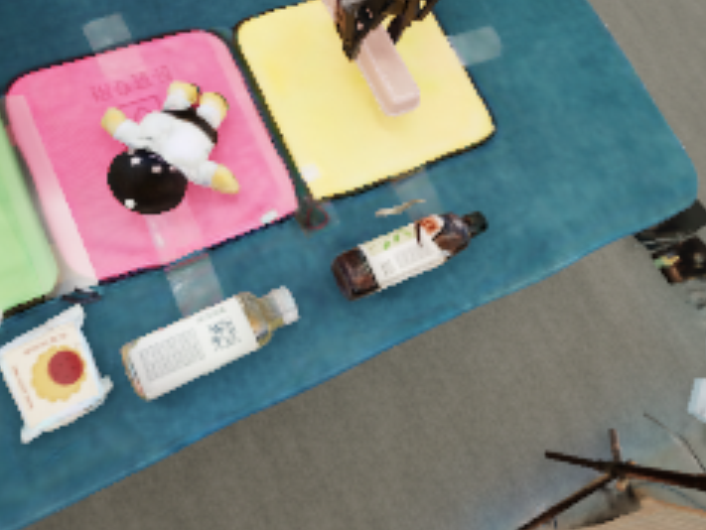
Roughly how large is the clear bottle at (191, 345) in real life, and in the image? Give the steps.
True size ≈ 16.5 cm
Edges: (128, 377), (276, 305)
Size in the image = √((276 − 128)² + (377 − 305)²) = 165 px
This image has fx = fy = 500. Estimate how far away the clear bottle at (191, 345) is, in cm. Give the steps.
Depth = focal length × true size ÷ size in the image = 500 × 16.5 ÷ 165 = 50.0 cm
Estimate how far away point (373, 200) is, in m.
0.645
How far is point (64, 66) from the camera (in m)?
0.640
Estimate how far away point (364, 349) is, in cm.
58.9
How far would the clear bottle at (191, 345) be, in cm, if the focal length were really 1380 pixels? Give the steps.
Depth = focal length × true size ÷ size in the image = 1380 × 16.5 ÷ 165 = 138.0 cm
